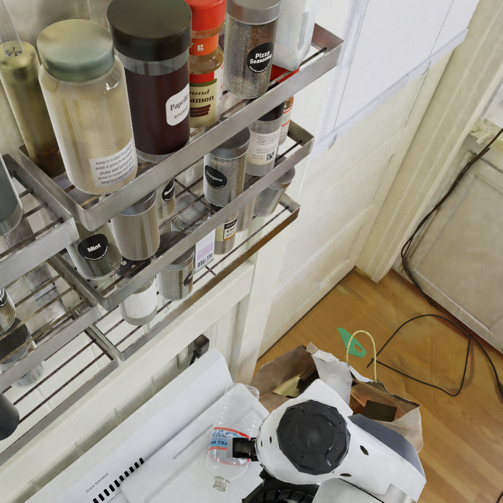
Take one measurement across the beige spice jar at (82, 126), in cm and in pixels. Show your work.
Actual size ≈ 5.3 cm
Edges: (54, 131), (131, 120)
Size in pixels = sqrt((131 - 54)^2 + (131 - 120)^2) = 78 px
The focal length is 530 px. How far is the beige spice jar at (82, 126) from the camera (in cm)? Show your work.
Distance = focal length * actual size / size in pixels = 530 * 5.3 / 78 = 36.0 cm
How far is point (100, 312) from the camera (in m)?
0.490
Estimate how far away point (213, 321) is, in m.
0.965
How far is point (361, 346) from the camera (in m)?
1.601
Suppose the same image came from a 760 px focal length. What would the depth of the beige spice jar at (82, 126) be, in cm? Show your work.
Distance = focal length * actual size / size in pixels = 760 * 5.3 / 78 = 51.6 cm
